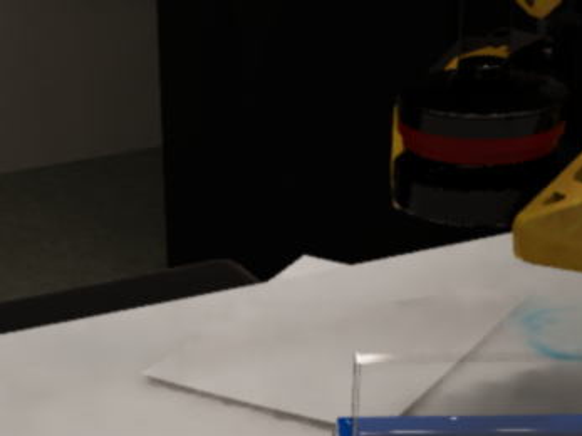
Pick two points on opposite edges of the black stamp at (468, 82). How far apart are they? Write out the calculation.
Actual size ≈ 4.7 cm
Edge pixels: (405, 82), (558, 82)
Size in the image = 558 - 405 = 153 px
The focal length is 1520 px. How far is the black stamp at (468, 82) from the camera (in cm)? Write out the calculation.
Depth = focal length × actual size / size in the image = 1520 × 4.7 / 153 = 46.7 cm
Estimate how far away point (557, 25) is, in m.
0.54
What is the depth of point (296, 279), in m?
0.67
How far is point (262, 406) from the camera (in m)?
0.57
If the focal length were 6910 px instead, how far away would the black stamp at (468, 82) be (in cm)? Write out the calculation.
Depth = focal length × actual size / size in the image = 6910 × 4.7 / 153 = 212.3 cm
